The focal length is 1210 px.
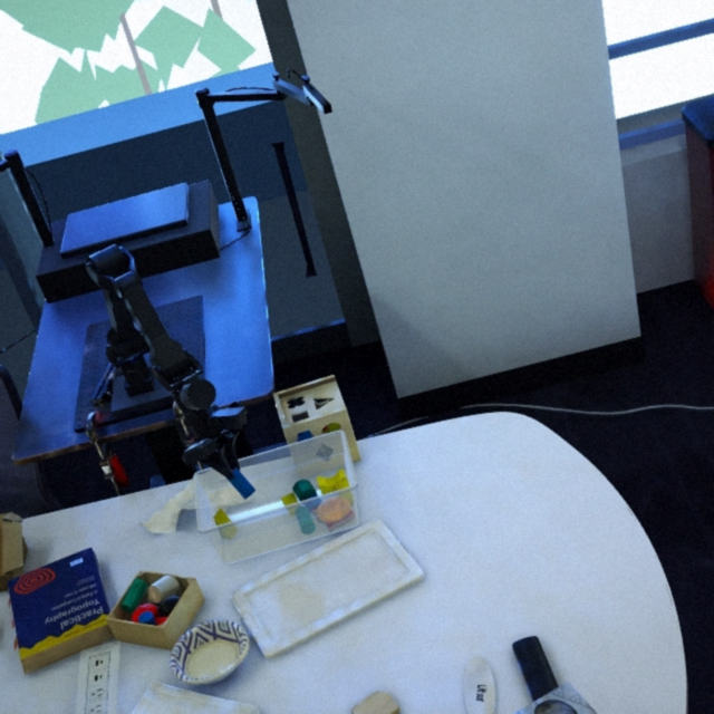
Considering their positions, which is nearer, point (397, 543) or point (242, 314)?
point (397, 543)

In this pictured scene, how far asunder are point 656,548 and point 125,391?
1482 mm

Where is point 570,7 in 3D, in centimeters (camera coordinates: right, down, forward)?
(57.9, -94.7, 328.9)

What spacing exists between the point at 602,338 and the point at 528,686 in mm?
2031

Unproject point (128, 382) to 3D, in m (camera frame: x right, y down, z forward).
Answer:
(-0.509, 0.056, 2.708)

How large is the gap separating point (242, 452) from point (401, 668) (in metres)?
1.762

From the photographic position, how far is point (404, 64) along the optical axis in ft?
10.908

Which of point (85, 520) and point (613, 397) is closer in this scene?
point (85, 520)

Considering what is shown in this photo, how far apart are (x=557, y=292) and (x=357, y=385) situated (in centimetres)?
81.6

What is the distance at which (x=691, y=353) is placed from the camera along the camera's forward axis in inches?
154.26

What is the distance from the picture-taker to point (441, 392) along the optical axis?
391.4 centimetres

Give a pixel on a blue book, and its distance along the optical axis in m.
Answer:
(44, 598), 2.421 m

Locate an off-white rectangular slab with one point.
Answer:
(335,575)

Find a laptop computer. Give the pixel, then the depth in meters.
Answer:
(89, 230), 3.300 meters

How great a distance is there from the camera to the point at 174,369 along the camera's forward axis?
2.386 meters

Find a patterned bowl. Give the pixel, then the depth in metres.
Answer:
[215,643], 2.267 metres

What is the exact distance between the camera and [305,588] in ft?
7.643

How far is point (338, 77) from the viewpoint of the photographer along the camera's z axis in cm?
332.5

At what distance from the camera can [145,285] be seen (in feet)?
10.510

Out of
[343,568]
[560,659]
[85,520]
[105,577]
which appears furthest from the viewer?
[85,520]

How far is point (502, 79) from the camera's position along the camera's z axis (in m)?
3.379
